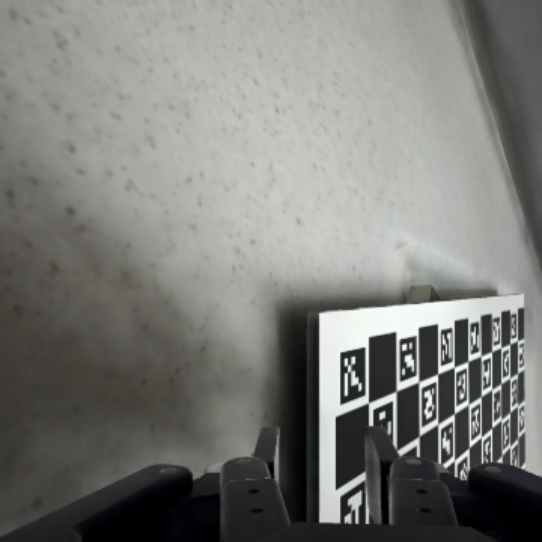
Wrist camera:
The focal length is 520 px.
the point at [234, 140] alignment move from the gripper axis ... left: 0.035 m; up: 0.118 m
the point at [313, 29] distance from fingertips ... 0.212 m
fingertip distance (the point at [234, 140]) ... 0.127 m
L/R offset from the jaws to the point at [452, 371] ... right: 0.089 m
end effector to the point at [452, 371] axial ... 0.156 m
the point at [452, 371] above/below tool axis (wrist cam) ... up: 0.003 m
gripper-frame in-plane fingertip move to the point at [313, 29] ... left: 0.001 m; up: 0.192 m
